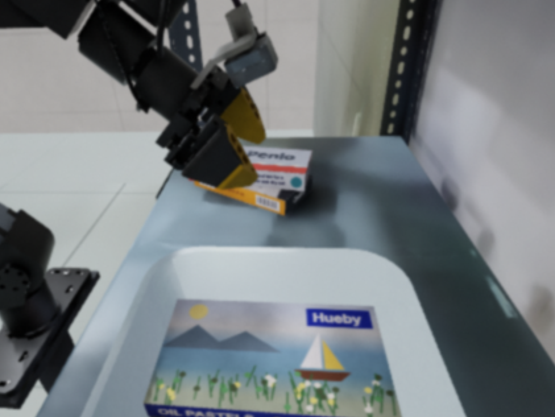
### Say the depth of the point at column 135, row 42. Report lengths in centimetres. Round it. Digits only.
31

### When you look at this photo, can you tell me which of the two, the point at column 342, row 285 or the crayon box near column 247, row 379, is positioned farther away from the camera that took it?
point at column 342, row 285

### Compared with the point at column 189, row 231, is the point at column 248, row 411 closer to the camera?
Yes.

### How far from the camera would you say the point at column 202, row 259 is in centimetres? Round it. Digits only.
30

### How much distance separates the camera from the point at column 170, row 403 in centimetres? Round it. Digits only.
22

### i need the depth for the point at column 115, row 0
Report lengths in centimetres. Round it. Digits only.
32

### Between the point at column 135, row 42 and the crayon box near column 247, row 379, what's the distance in centimetres? Round it. Digits only.
29

